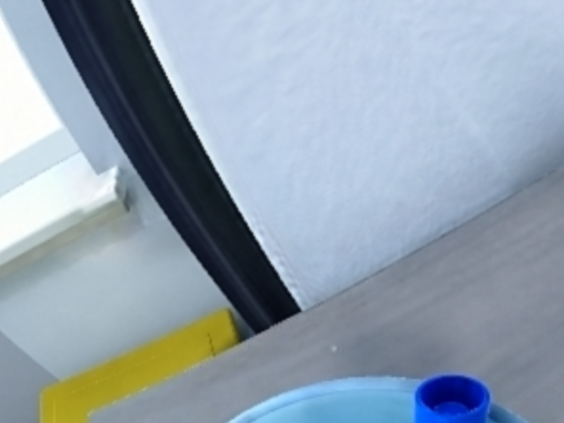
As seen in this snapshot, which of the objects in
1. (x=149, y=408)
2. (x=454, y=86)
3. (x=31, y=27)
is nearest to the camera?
(x=454, y=86)

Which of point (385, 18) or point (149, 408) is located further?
point (149, 408)

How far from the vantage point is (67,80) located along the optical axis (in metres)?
0.398

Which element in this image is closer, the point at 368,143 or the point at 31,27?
the point at 368,143

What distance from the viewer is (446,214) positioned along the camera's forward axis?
0.282 meters

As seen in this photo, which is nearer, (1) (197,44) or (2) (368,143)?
(1) (197,44)

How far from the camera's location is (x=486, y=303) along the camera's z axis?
220 millimetres

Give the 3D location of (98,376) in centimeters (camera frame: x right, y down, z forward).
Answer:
(-23.6, 20.7, 55.6)

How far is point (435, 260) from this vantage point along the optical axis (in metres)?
0.252

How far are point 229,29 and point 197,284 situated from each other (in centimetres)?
42.7

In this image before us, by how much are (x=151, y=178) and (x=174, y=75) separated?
21.8 centimetres

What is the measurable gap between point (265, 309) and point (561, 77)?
358mm

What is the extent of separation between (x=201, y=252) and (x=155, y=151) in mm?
124

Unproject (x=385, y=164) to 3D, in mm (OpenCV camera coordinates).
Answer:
(54, -24, 247)

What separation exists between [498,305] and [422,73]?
122mm

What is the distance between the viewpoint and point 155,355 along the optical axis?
21.63 inches

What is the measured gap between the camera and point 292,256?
26.7cm

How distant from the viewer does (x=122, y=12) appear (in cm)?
31.7

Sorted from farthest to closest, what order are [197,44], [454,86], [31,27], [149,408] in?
[31,27]
[149,408]
[454,86]
[197,44]

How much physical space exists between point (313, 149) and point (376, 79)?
45 mm

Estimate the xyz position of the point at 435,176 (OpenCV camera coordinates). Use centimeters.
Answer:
(8.6, -1.9, 26.1)

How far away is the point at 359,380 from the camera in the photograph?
99 millimetres

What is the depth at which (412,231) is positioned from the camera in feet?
0.925
